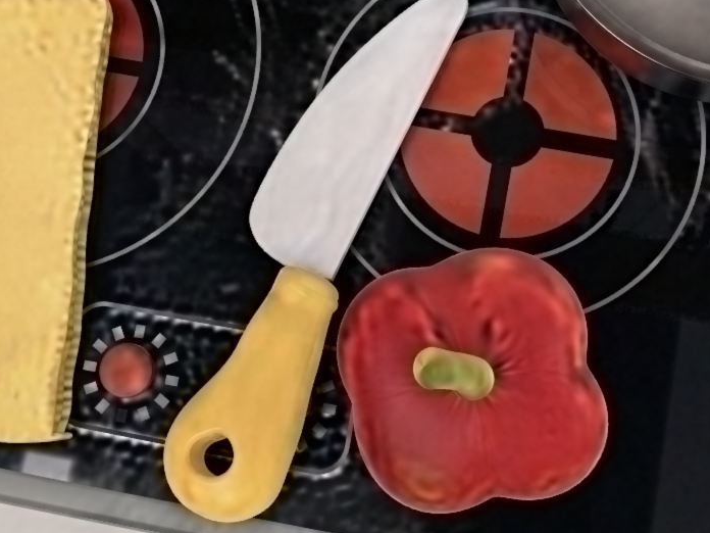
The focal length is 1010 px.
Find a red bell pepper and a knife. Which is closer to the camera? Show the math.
Red bell pepper: at (476, 423), depth ≈ 17.2 cm
Knife: at (372, 125), depth ≈ 23.1 cm
Comparison: 17.2 < 23.1
Answer: red bell pepper
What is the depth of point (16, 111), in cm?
23.4
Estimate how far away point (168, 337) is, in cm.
23.0
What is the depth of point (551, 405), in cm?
17.2
